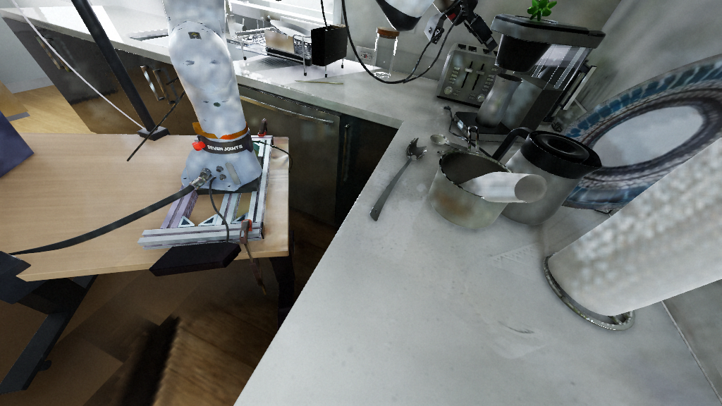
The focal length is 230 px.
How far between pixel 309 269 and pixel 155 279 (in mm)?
818

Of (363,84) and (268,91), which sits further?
(363,84)

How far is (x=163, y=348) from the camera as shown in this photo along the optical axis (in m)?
1.02

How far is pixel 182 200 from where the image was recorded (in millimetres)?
659

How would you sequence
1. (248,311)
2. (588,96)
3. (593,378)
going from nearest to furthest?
1. (593,378)
2. (588,96)
3. (248,311)

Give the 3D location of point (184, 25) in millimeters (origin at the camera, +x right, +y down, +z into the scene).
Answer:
(-349, -352, 447)

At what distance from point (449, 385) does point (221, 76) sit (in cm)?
65.8

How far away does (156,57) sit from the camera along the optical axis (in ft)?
3.70

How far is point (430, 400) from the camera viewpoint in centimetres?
29.2

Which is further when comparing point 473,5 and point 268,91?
point 268,91

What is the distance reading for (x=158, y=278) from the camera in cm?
123.7

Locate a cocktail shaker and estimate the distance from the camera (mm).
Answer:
[495,108], 778 mm

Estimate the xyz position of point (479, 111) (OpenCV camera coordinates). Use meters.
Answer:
(0.433, -0.333, 0.825)

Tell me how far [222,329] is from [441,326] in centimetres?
117.5

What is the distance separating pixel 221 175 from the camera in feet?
2.17

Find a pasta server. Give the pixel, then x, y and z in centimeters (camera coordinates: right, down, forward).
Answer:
(415, 151), at (17.3, -16.4, 71.7)

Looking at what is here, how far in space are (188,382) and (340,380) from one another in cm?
109.7

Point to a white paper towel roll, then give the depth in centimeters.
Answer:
(682,256), 28.3 centimeters

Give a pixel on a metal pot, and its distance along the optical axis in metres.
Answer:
(469, 163), 0.565 metres

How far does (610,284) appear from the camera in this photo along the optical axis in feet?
1.15

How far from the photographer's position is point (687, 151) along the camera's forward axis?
428mm
